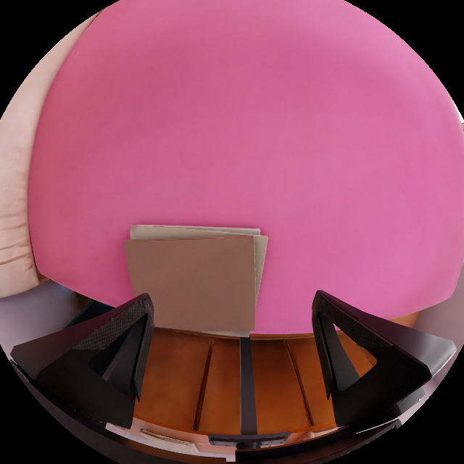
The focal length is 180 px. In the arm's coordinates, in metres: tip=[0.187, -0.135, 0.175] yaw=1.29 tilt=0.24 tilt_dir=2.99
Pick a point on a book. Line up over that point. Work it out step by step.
Book: at (138, 230)
Spot straight below the gripper: (235, 238)
Offset right in the image ≈ -0.178 m
Offset up in the image ≈ 0.014 m
Image right, in the arm's axes = (cos(yaw), sin(yaw)) = (cos(1.29), sin(1.29)) = (0.277, 0.961)
Image up, in the arm's axes = (-sin(yaw), cos(yaw)) = (-0.961, 0.277)
Move = offset right × image right + offset up × image up = -0.178 × (0.277, 0.961) + 0.014 × (-0.961, 0.277) = (-0.063, -0.167) m
Target = tip + move = (0.187, -0.135) + (-0.063, -0.167) = (0.124, -0.302) m
Length of the move = √((-0.063)² + (-0.167)²) = 0.178 m
Lined up before moving (within 0.02 m)? 0.178 ≥ 0.02, so no
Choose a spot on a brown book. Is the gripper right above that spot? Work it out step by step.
Brown book: at (182, 278)
Spot straight below the gripper: (235, 238)
Offset right in the image ≈ -0.092 m
Offset up in the image ≈ -0.069 m
Image right, in the arm's axes = (cos(yaw), sin(yaw)) = (cos(1.29), sin(1.29)) = (0.277, 0.961)
Image up, in the arm's axes = (-sin(yaw), cos(yaw)) = (-0.961, 0.277)
Move = offset right × image right + offset up × image up = -0.092 × (0.277, 0.961) + (-0.069) × (-0.961, 0.277) = (0.041, -0.108) m
Target = tip + move = (0.187, -0.135) + (0.041, -0.108) = (0.228, -0.243) m
Length of the move = √(0.041² + (-0.108)²) = 0.116 m
Lined up (within 0.02 m)? 0.116 ≥ 0.02, so no
